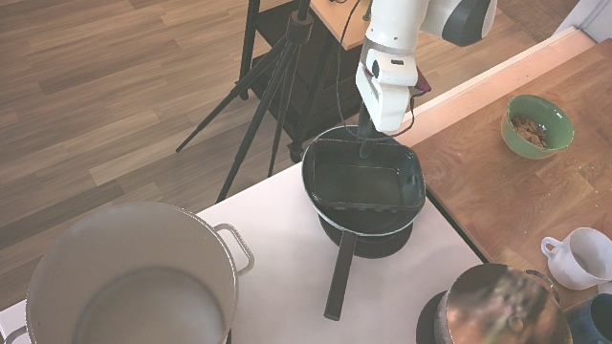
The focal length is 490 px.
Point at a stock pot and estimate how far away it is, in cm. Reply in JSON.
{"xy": [178, 300], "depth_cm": 78.1}
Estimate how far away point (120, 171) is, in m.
1.913
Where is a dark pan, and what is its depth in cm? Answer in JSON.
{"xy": [375, 219], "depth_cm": 92.9}
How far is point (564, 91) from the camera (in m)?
1.248
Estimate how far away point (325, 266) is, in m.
0.880
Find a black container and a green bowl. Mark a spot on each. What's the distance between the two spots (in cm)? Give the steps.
Black container: at (380, 172), depth ≈ 97.7 cm
Green bowl: at (555, 131), depth ≈ 110.2 cm
Offset across the image ≈ 42.3 cm
Depth offset = 110.2 - 97.7 = 12.5 cm
Distance = √(offset across the image² + depth offset²) = √(42.3² + 12.5²) = 44.1 cm
